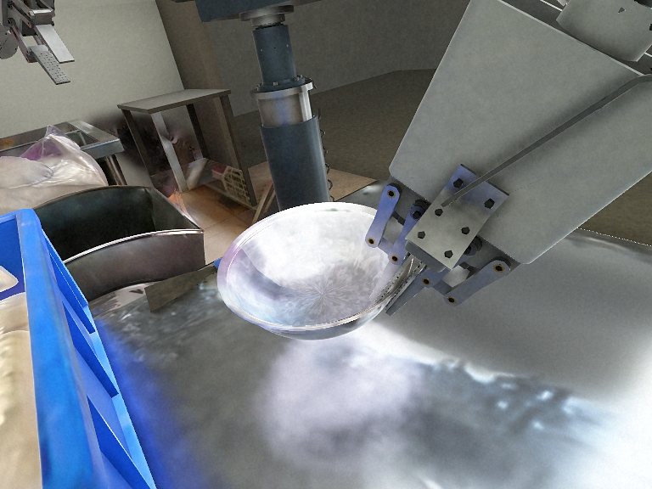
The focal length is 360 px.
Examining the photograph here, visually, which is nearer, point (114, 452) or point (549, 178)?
point (549, 178)

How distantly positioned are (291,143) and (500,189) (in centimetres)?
76.1

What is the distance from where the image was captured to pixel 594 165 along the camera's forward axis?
14.5cm

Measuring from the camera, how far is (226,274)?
1.060 feet

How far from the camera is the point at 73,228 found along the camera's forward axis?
2.881ft

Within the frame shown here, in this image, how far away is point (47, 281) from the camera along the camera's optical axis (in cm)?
25.9

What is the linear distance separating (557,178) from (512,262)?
2.35 inches

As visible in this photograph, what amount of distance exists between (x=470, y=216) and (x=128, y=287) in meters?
0.604

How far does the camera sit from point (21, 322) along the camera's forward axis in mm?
324

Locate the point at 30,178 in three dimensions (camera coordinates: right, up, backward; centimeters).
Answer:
(-71.7, 16.0, -86.3)

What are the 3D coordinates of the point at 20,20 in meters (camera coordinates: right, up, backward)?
(-0.476, 0.349, -0.556)

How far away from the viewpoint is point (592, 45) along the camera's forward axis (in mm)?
130

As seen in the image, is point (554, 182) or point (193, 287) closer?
point (554, 182)

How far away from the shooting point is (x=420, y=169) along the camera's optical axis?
193mm

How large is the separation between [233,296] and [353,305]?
11.1cm

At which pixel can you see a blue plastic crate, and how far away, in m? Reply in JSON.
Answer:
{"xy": [72, 375], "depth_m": 0.175}

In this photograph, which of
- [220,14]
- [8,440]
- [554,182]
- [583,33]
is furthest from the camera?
[220,14]

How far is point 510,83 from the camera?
146mm
